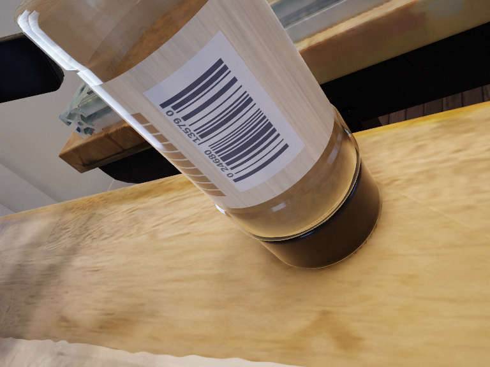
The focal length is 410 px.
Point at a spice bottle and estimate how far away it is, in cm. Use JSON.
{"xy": [212, 112], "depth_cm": 8.5}
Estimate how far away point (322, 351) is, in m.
0.112
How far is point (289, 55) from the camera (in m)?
0.093
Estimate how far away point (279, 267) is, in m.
0.138
